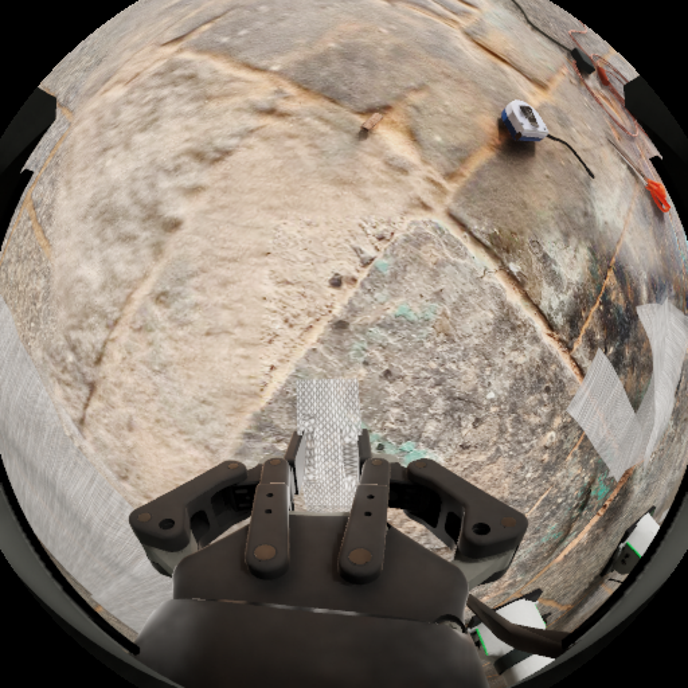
The gray mesh band seen at (610,403) has a depth from the camera of 26.2 centimetres.
Of the spot at pixel (437,602) and the spot at pixel (470,531), the camera is closer to the spot at pixel (437,602).
The estimated distance from the spot at pixel (394,621) to the gray mesh band seen at (610,403) is 45.2 centimetres.
